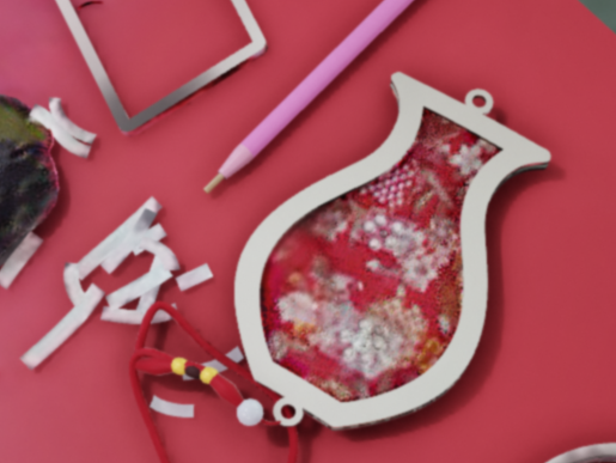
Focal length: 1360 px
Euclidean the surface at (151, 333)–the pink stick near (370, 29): 12.9 centimeters
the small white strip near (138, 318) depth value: 44.8 centimeters
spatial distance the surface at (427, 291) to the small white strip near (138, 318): 9.5 centimeters
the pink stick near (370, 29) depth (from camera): 47.3 centimeters
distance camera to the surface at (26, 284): 45.4 centimeters
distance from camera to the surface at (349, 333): 43.7 centimeters
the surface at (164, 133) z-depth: 47.0 centimeters
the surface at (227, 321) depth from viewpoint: 44.9 centimeters
